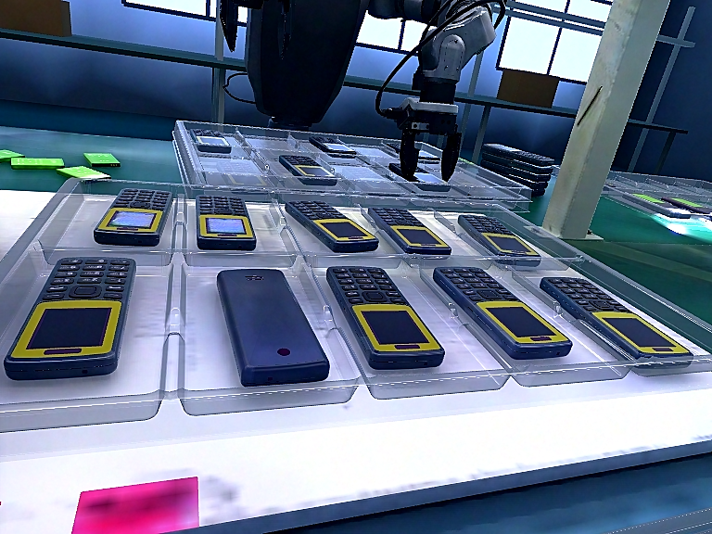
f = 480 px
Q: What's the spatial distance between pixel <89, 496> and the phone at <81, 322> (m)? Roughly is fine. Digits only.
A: 0.10
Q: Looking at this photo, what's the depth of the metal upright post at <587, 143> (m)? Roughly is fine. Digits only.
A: 0.59
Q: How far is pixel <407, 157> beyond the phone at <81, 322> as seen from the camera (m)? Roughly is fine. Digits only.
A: 0.43
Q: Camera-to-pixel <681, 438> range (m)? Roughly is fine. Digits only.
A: 0.27
